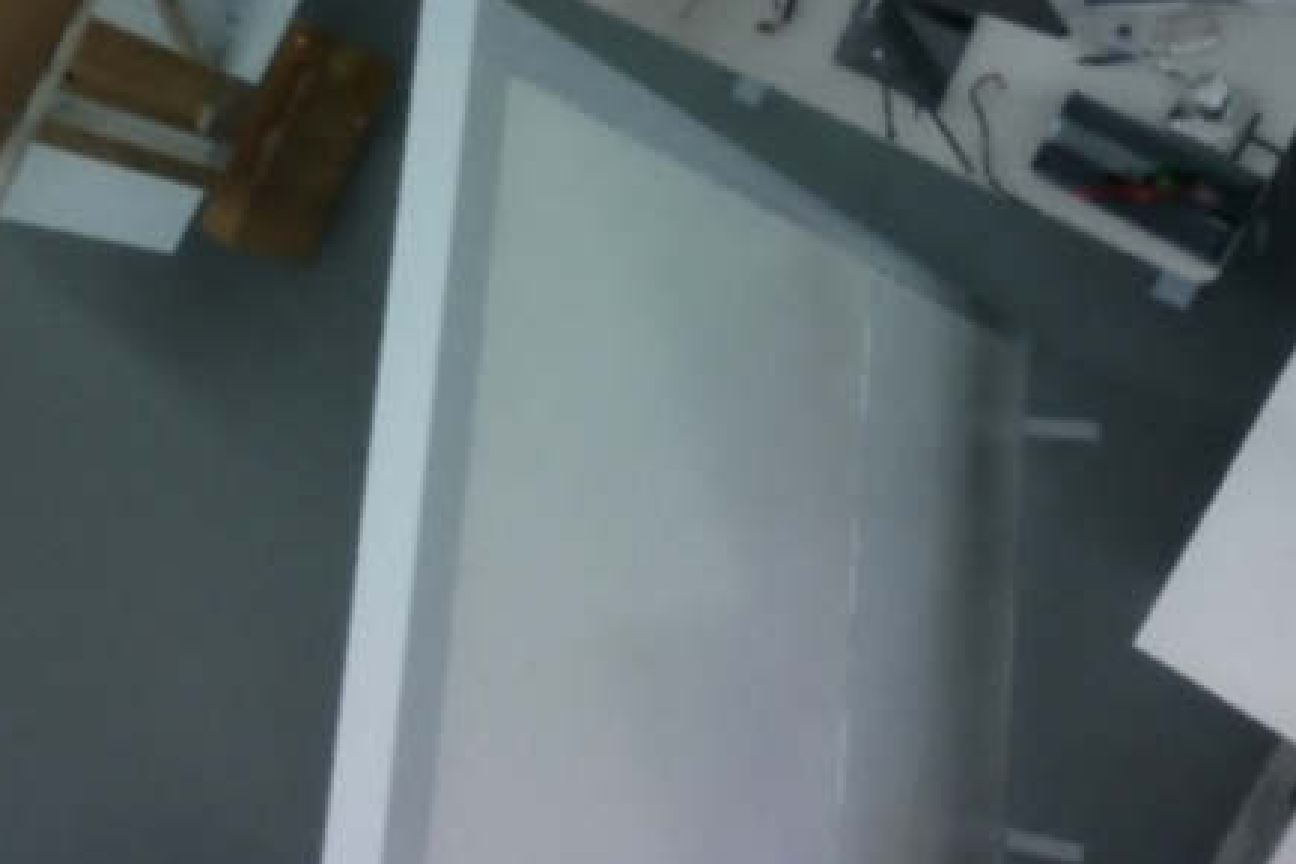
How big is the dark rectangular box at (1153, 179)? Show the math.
Actual size ≈ 23.9 cm
Edge pixels: (1050, 128), (1244, 225)
Size in pixels = √((1244 − 1050)² + (225 − 128)²) = 217 px
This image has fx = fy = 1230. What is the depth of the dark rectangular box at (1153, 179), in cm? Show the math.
Distance = focal length × actual size / size in pixels = 1230 × 23.9 / 217 = 135.5 cm
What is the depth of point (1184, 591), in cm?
132.5
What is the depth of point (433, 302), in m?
0.545
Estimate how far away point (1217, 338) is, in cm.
205.0
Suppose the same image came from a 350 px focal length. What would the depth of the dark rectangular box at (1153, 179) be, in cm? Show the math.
Distance = focal length × actual size / size in pixels = 350 × 23.9 / 217 = 38.5 cm
